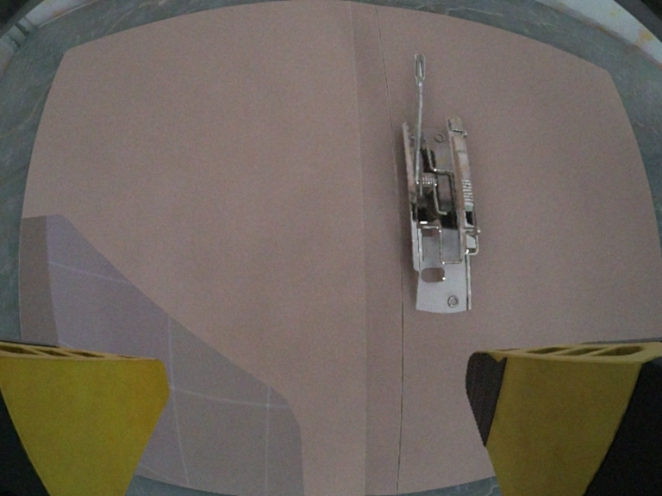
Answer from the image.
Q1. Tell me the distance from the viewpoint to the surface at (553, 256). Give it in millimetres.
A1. About 152 mm from the camera.

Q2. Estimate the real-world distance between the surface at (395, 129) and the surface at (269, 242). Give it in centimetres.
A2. roughly 9 cm

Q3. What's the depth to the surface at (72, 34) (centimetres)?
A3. Around 19 cm.

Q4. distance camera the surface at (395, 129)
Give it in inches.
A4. Maybe 6 in.

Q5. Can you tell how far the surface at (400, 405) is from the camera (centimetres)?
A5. Somewhere near 14 cm.

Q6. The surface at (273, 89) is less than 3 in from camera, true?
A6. No.

